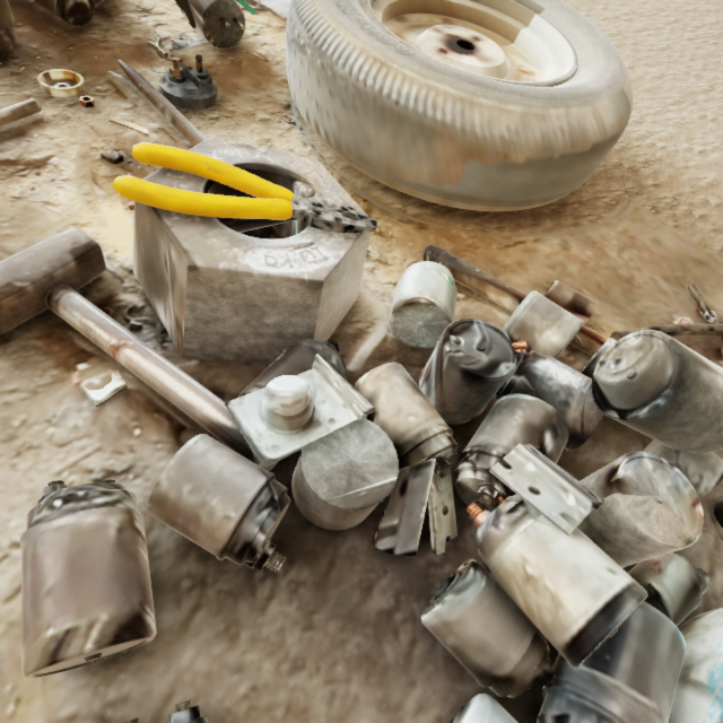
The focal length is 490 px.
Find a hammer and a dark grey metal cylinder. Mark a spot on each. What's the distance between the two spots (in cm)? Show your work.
Hammer: pixel (36, 267), depth ≈ 35.5 cm
Dark grey metal cylinder: pixel (453, 385), depth ≈ 35.4 cm
Gap across the image ≈ 31.3 cm
Depth gap = 35.5 − 35.4 = 0.1 cm
Total distance = √(gap across the image² + depth gap²) = √(31.3² + 0.1²) = 31.3 cm
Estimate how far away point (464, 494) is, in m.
0.342
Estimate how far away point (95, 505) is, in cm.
25.2
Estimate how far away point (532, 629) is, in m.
0.273
